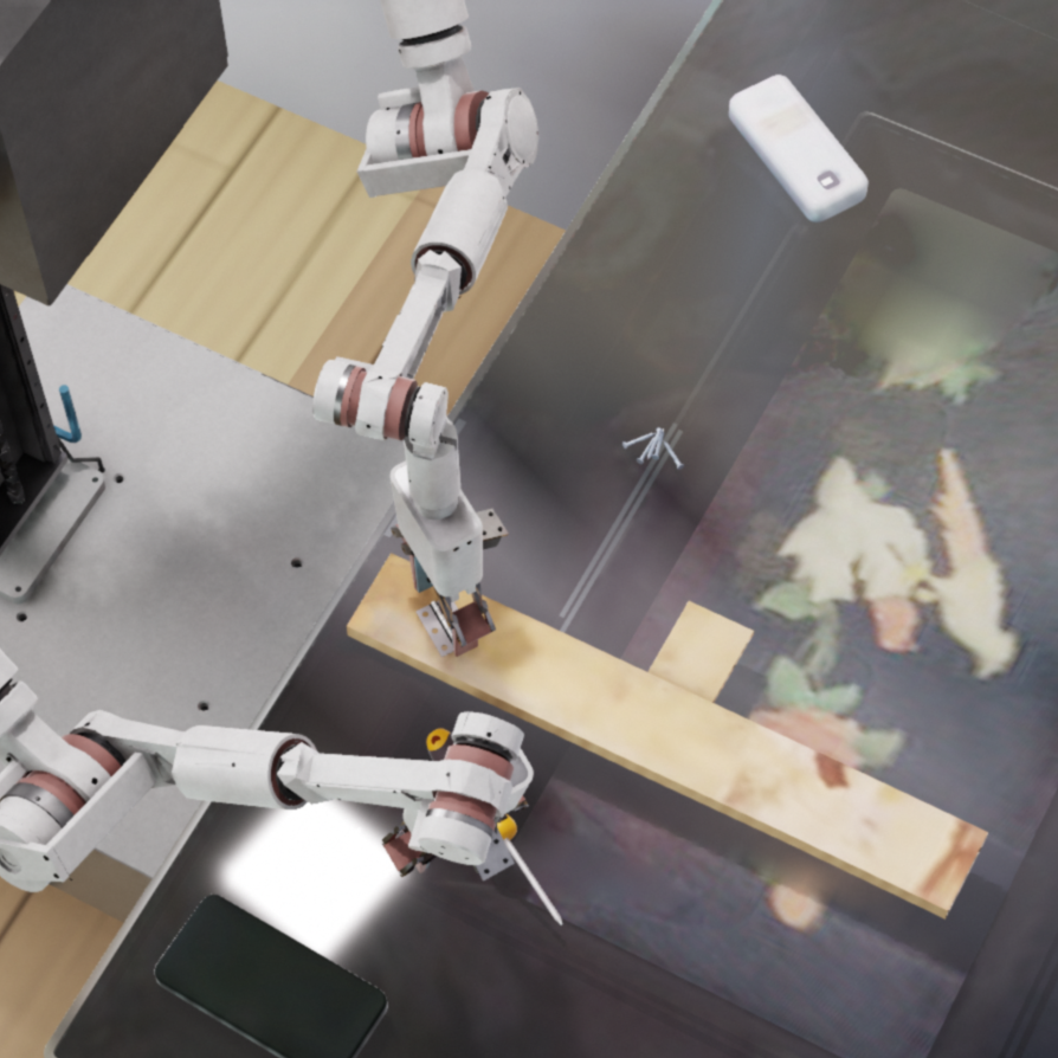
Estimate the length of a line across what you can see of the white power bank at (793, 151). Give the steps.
Physical size: about 6.6 cm
Opposite edges: (770, 170), (826, 126)
Apparent size = sqrt((826 - 770)^2 + (170 - 126)^2) = 71 px
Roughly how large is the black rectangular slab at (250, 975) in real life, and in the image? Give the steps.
Physical size: about 17.6 cm
Opposite edges: (178, 932), (364, 1044)
Apparent size = sqrt((364 - 178)^2 + (1044 - 932)^2) = 217 px
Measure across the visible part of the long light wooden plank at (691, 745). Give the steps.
Physical size: about 55.2 cm
Opposite edges: (367, 592), (966, 875)
Apparent size = sqrt((966 - 367)^2 + (875 - 592)^2) = 662 px
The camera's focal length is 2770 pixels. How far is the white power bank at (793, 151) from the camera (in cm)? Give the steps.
Distance = focal length * physical size / apparent size = 2770 * 6.6 / 71 = 257.5 cm
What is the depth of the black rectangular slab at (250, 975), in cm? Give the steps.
Distance = focal length * physical size / apparent size = 2770 * 17.6 / 217 = 224.7 cm
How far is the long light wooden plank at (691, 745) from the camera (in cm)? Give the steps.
Distance = focal length * physical size / apparent size = 2770 * 55.2 / 662 = 231.0 cm
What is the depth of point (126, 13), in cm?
203.5
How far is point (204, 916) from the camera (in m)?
2.21
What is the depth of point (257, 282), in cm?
353.7
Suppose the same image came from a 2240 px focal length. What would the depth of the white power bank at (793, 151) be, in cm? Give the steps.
Distance = focal length * physical size / apparent size = 2240 * 6.6 / 71 = 208.2 cm
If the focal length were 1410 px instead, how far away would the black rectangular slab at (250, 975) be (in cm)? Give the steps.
Distance = focal length * physical size / apparent size = 1410 * 17.6 / 217 = 114.4 cm
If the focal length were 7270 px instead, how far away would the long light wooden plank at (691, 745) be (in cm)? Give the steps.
Distance = focal length * physical size / apparent size = 7270 * 55.2 / 662 = 606.2 cm
